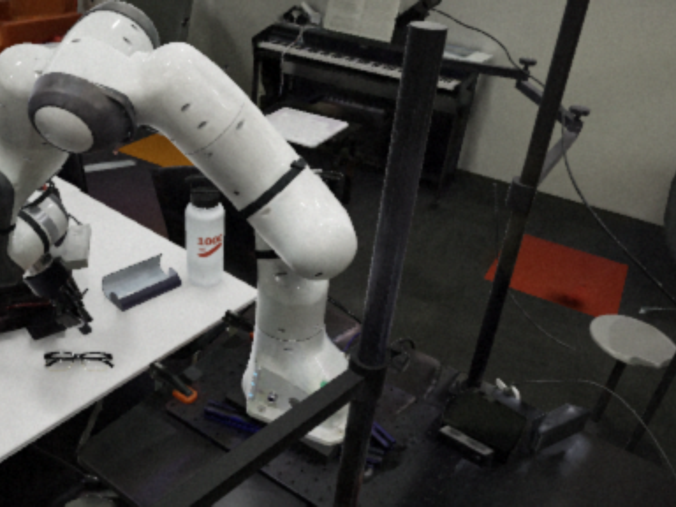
| lens-to-white water bottle at (205, 263) distance | 1.5 metres |
| the robot desk at (187, 446) distance to camera | 1.0 metres |
| camera depth of point (558, 432) | 1.1 metres |
| the glasses case at (113, 287) z-depth | 1.4 metres |
